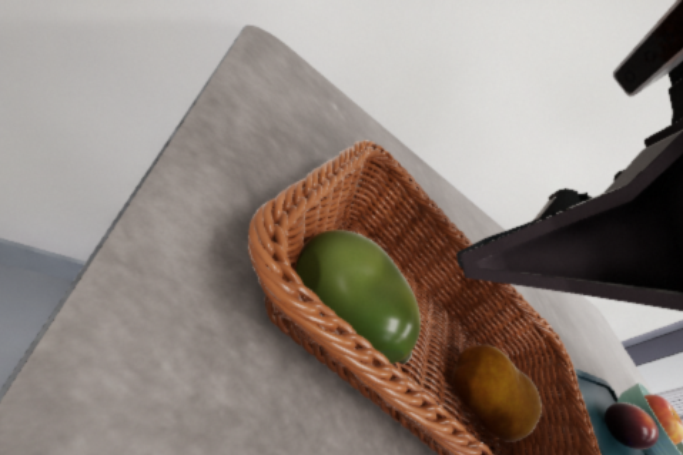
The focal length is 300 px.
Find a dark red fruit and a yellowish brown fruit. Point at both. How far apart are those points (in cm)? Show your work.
Dark red fruit: at (630, 430), depth ≈ 43.5 cm
Yellowish brown fruit: at (504, 411), depth ≈ 21.1 cm
Gap in the image plane ≈ 30.7 cm
Depth gap = 43.5 − 21.1 = 22.4 cm
Total distance = √(gap in the image plane² + depth gap²) = √(30.7² + 22.4²) = 38.0 cm
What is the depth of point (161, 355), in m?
0.127
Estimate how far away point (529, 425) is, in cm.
21.6
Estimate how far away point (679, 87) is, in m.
0.146
